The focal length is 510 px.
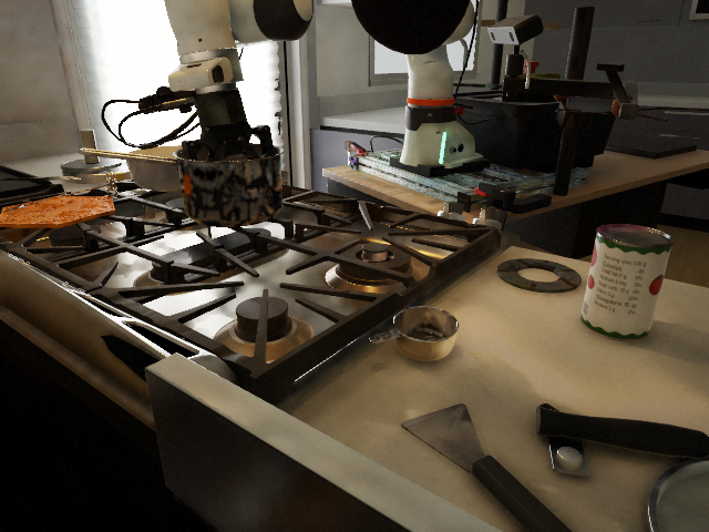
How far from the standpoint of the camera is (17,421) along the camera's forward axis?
71.2 cm

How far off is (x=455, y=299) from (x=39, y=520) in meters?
0.755

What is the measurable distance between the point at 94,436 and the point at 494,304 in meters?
0.481

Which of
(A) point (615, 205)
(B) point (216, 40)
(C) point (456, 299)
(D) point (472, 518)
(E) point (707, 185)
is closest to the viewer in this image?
(D) point (472, 518)

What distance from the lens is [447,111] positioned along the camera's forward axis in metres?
1.233

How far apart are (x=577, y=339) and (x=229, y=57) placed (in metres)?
0.603

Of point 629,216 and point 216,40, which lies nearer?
point 216,40

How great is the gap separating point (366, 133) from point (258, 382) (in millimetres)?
2148

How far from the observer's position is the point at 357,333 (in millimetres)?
518

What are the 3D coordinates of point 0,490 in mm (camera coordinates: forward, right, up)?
(950, -663, -420)

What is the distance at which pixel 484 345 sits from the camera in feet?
1.815

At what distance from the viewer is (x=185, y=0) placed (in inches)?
27.36

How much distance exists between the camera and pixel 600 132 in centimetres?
141.7

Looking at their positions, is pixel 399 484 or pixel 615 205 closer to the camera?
pixel 399 484

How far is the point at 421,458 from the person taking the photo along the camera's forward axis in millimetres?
397

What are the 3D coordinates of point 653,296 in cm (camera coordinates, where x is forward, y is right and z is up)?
(54.4, 32.0, -3.3)

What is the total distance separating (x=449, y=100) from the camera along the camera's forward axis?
1.217 meters
